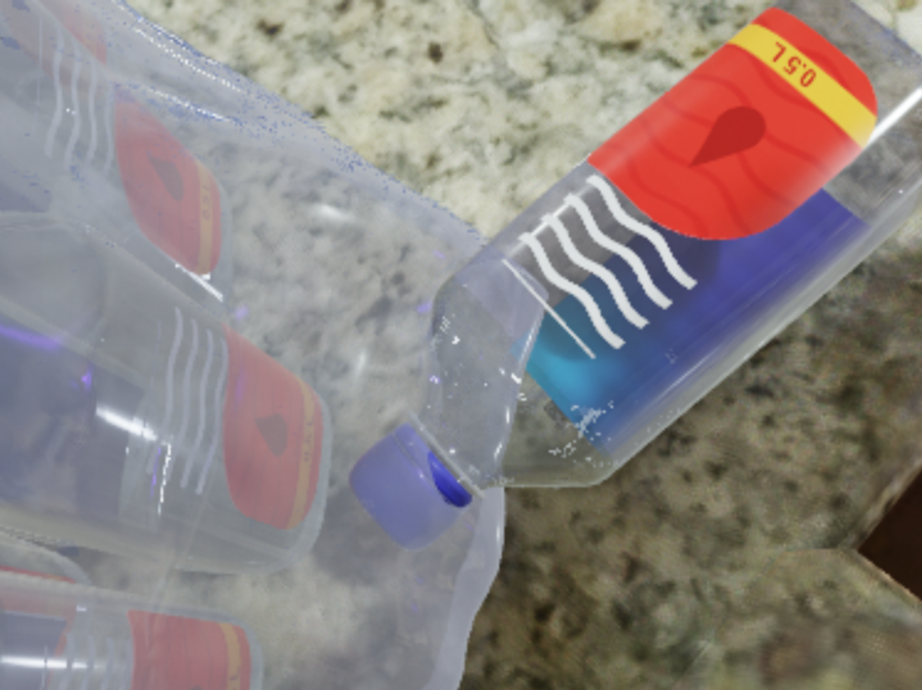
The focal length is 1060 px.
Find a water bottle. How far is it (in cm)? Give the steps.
Location: (826, 85)
Edges: (430, 454), (915, 49)
Apparent size = √((915 - 430)² + (454 - 49)²) = 632 px
True size ≈ 15.7 cm
Distance = focal length × true size / apparent size = 1060 × 15.7 / 632 = 26.3 cm
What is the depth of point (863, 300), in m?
0.309
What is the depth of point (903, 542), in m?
1.096
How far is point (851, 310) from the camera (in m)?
0.309
